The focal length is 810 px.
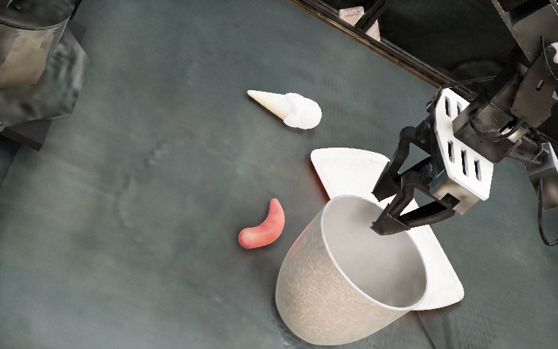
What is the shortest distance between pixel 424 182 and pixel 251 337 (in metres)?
0.211

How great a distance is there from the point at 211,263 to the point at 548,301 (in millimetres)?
533

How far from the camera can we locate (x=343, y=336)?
739mm

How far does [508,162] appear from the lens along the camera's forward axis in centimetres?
127.3

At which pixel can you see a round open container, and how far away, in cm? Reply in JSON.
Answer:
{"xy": [340, 307], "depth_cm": 71.0}

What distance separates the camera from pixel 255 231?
2.637 ft

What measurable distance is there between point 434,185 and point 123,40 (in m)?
0.411

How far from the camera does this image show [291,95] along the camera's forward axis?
0.972m

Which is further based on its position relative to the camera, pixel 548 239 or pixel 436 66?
pixel 436 66

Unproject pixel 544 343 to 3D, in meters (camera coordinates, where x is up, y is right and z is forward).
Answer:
(-0.211, 0.332, 1.013)

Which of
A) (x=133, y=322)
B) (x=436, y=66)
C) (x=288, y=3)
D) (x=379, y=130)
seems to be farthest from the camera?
(x=436, y=66)

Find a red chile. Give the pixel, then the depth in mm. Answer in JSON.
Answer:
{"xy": [275, 216], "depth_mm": 841}

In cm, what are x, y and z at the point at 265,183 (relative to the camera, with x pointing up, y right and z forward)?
(-1.0, -1.5, 89.3)

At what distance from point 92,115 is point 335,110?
1.228 ft

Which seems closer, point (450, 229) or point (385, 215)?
point (385, 215)

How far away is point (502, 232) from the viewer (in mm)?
1126

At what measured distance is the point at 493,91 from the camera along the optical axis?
0.696 m

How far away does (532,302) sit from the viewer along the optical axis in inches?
41.56

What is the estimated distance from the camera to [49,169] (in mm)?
728
